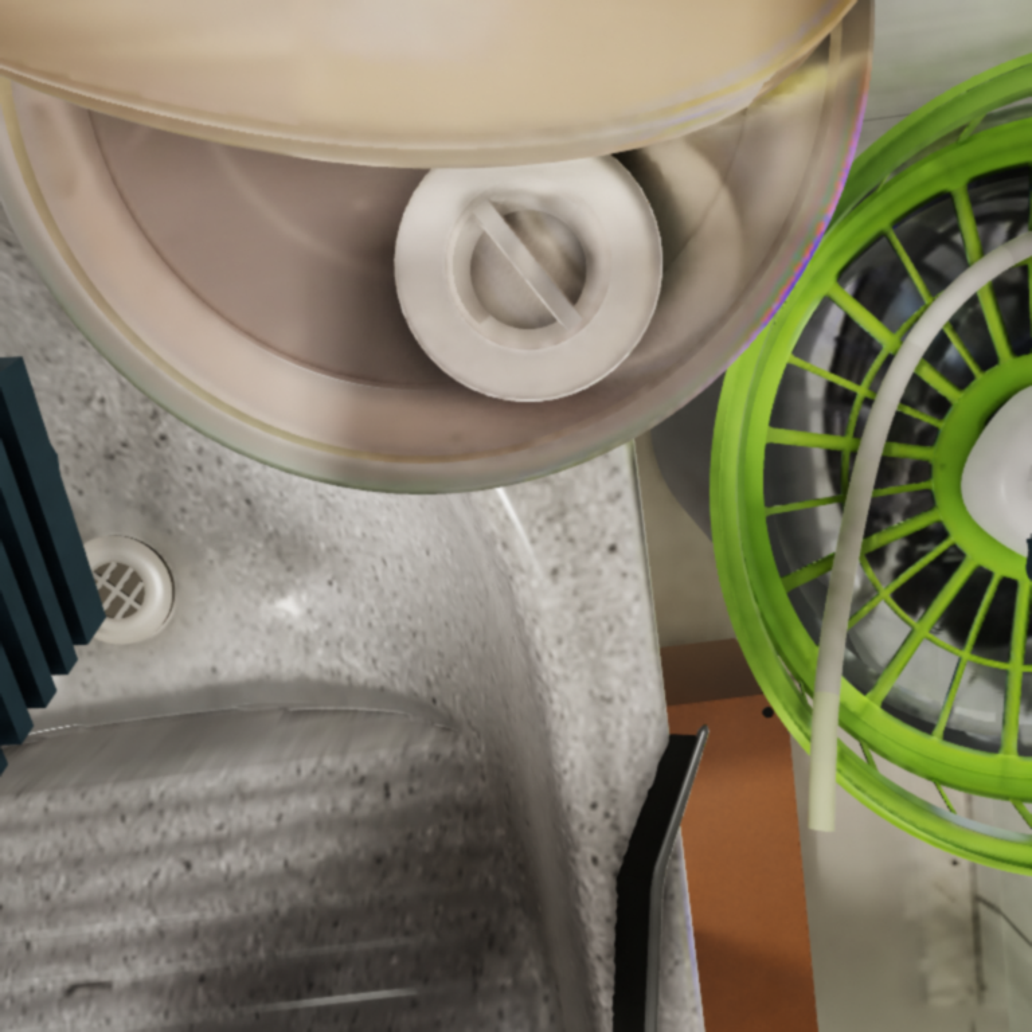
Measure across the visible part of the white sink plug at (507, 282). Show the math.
Physical span ≈ 3.5 cm
Edges: (397, 291), (662, 271)
Span in the image = √((662 - 397)² + (291 - 271)²) = 266 px
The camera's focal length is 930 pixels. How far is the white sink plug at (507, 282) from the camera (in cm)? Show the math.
Depth = focal length × physical span / span in the image = 930 × 3.5 / 266 = 12.2 cm
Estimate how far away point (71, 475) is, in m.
0.465
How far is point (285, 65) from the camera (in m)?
0.096
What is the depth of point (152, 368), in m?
0.142
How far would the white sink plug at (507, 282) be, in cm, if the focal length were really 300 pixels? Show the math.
Depth = focal length × physical span / span in the image = 300 × 3.5 / 266 = 3.9 cm
